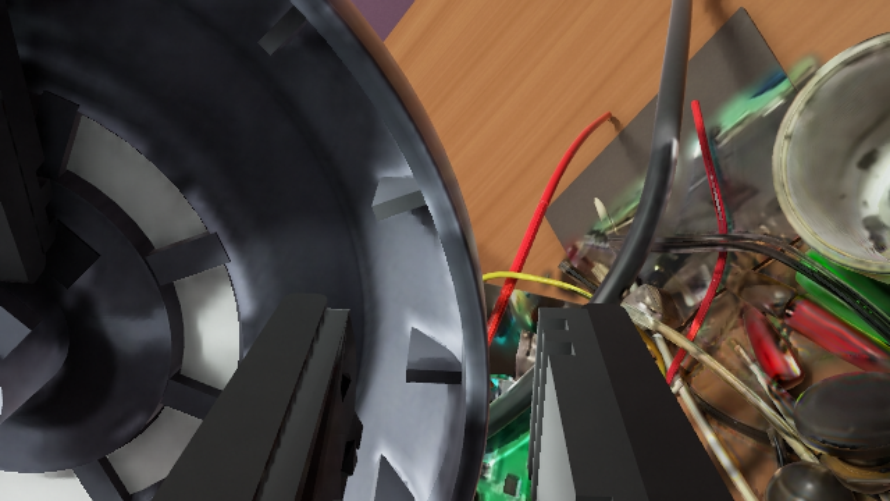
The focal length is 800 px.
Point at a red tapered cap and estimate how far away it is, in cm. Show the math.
Position in the image: (762, 338)
Endpoints: (747, 310), (793, 386)
Apparent span = √((793 - 747)² + (386 - 310)²) = 89 px
True span ≈ 3.6 cm
Depth = focal length × true span / apparent span = 800 × 3.6 / 89 = 32.4 cm
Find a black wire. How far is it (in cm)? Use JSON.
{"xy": [883, 330], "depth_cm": 28.4}
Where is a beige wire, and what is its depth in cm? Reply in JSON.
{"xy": [714, 365], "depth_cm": 33.3}
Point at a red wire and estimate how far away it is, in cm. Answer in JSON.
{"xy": [718, 198], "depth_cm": 33.0}
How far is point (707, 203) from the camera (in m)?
0.369
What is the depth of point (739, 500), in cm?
34.0
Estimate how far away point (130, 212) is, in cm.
8.0
